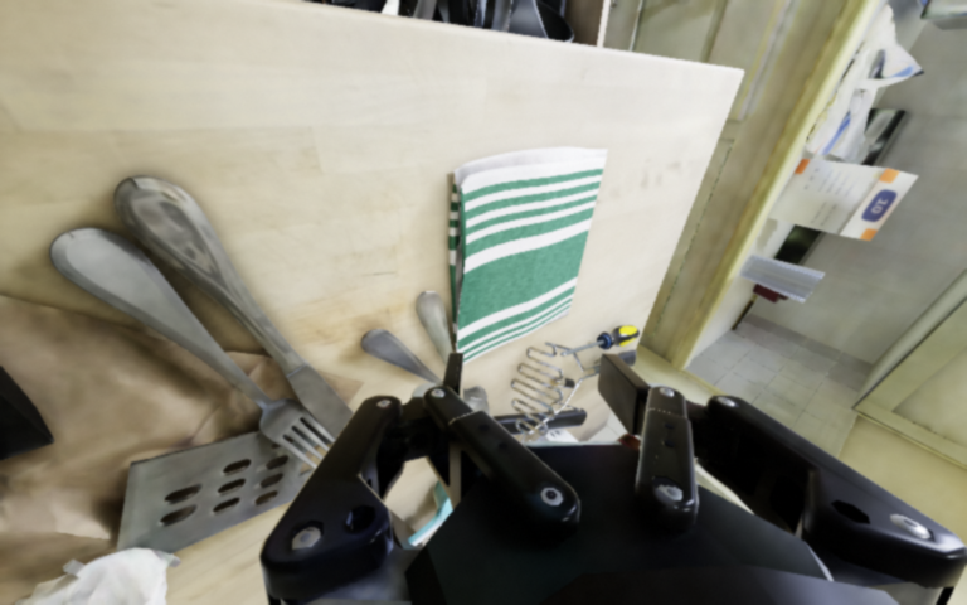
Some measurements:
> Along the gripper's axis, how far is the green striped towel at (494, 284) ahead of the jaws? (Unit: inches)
4.1 inches
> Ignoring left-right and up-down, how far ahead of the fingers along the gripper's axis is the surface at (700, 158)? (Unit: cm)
26.6 centimetres
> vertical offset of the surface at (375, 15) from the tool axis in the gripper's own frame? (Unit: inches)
up by 6.6 inches
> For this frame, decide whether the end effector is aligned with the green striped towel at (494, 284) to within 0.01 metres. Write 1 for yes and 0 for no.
0
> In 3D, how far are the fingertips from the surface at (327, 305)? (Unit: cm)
13.1 centimetres
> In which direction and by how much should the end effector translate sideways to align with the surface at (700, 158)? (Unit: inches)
right by 10.1 inches
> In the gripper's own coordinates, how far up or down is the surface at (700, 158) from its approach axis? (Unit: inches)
up by 5.8 inches
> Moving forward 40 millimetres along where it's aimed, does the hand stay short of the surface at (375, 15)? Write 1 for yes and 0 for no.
0
